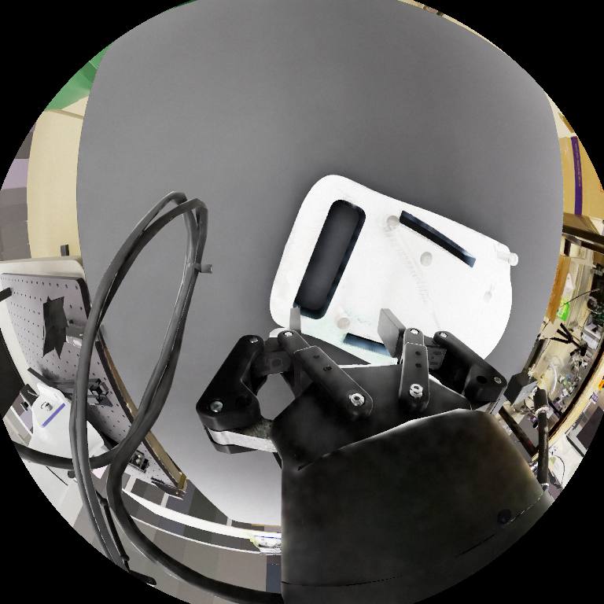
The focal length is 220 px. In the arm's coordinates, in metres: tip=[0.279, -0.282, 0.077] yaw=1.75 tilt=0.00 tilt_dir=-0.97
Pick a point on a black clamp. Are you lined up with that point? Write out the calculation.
Black clamp: at (512, 393)
Spot straight below the gripper: (337, 311)
Error right in the picture: about 0.358 m
Error up in the picture: about -0.172 m
Picture right, in the arm's axes = (cos(yaw), sin(yaw)) = (cos(1.75), sin(1.75)) = (-0.178, 0.984)
Picture up, in the arm's axes = (-sin(yaw), cos(yaw)) = (-0.984, -0.178)
Move = error right * picture right + error up * picture up = 0.358 * (-0.178, 0.984) + (-0.172) * (-0.984, -0.178) = (0.106, 0.383) m
New position = tip + move = (0.279, -0.282) + (0.106, 0.383) = (0.385, 0.101) m
Distance to move = sqrt(0.106^2 + 0.383^2) = 0.397 m
Lined up (within 0.02 m)? 0.397 >= 0.02, so no
